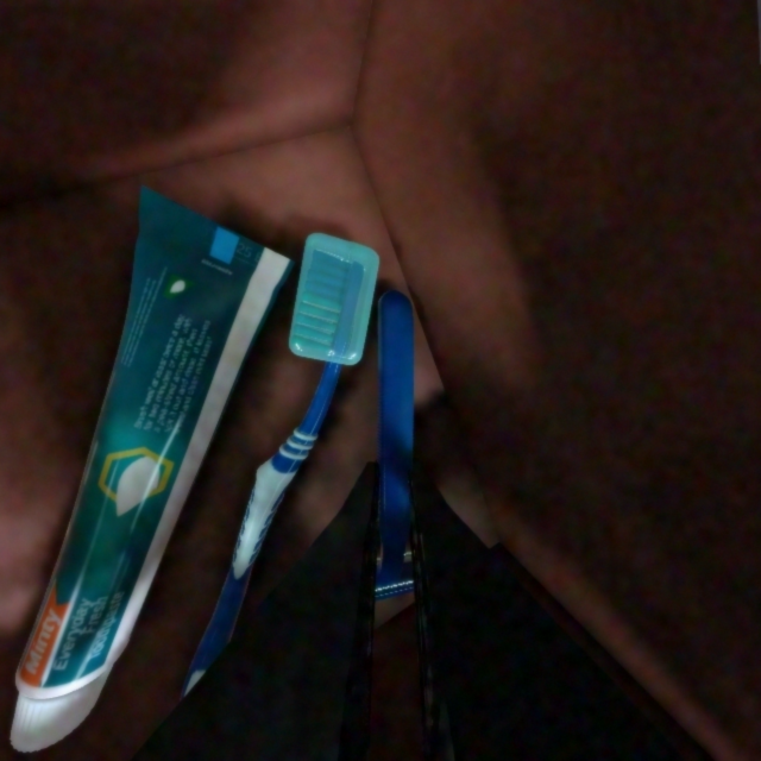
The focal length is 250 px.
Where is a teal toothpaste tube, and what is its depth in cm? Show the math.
Pixel: (199, 312)
Edge pixels: (102, 674), (218, 223)
Size in pixels = √((218 - 102)² + (674 - 223)²) = 466 px
Physical size ≈ 12.5 cm
Depth = focal length · physical size / size in pixels = 250 · 12.5 / 466 = 6.7 cm
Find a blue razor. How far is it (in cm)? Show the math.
Pixel: (395, 304)
Edge pixels: (394, 290), (394, 596)
Size in pixels = 596 - 290 = 306 px
Physical size ≈ 11.1 cm
Depth = focal length · physical size / size in pixels = 250 · 11.1 / 306 = 9.1 cm
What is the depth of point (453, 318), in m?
0.077
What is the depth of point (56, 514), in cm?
7.4
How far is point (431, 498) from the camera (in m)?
0.064
